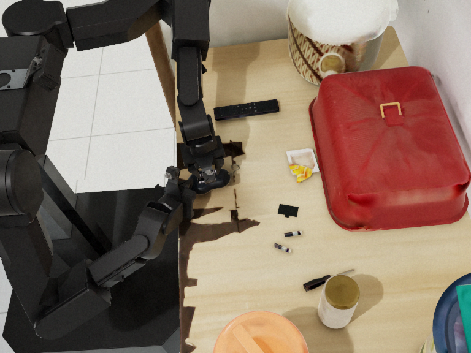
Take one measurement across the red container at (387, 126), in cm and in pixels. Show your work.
True span ≈ 41.4 cm
Opposite edges: (382, 69), (398, 228)
Span in pixels = sqrt((398 - 382)^2 + (228 - 69)^2) = 160 px
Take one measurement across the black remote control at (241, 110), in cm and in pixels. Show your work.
True span ≈ 18.7 cm
Opposite edges: (214, 114), (278, 105)
Span in pixels = sqrt((278 - 214)^2 + (114 - 105)^2) = 65 px
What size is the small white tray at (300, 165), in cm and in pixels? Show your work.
True span ≈ 7.4 cm
Opposite edges: (289, 167), (315, 159)
Span in pixels = sqrt((315 - 289)^2 + (167 - 159)^2) = 27 px
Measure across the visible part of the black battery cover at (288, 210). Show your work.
True span ≈ 4.8 cm
Opposite edges: (278, 209), (297, 212)
Span in pixels = sqrt((297 - 278)^2 + (212 - 209)^2) = 19 px
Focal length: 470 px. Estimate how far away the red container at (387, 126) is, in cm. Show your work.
Depth = focal length * true span / span in pixels = 470 * 41.4 / 160 = 121.6 cm
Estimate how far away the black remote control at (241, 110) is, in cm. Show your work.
Depth = focal length * true span / span in pixels = 470 * 18.7 / 65 = 135.2 cm
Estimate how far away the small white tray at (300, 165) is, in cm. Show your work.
Depth = focal length * true span / span in pixels = 470 * 7.4 / 27 = 128.8 cm
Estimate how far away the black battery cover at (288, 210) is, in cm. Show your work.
Depth = focal length * true span / span in pixels = 470 * 4.8 / 19 = 118.7 cm
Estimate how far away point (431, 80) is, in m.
1.210
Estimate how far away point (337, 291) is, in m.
0.919
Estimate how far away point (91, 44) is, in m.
1.109
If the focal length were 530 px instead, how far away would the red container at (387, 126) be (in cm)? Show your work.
Depth = focal length * true span / span in pixels = 530 * 41.4 / 160 = 137.1 cm
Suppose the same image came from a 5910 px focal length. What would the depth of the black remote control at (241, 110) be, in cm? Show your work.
Depth = focal length * true span / span in pixels = 5910 * 18.7 / 65 = 1700.3 cm
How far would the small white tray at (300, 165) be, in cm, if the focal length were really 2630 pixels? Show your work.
Depth = focal length * true span / span in pixels = 2630 * 7.4 / 27 = 720.8 cm
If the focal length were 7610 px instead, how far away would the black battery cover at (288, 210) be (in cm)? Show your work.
Depth = focal length * true span / span in pixels = 7610 * 4.8 / 19 = 1922.5 cm
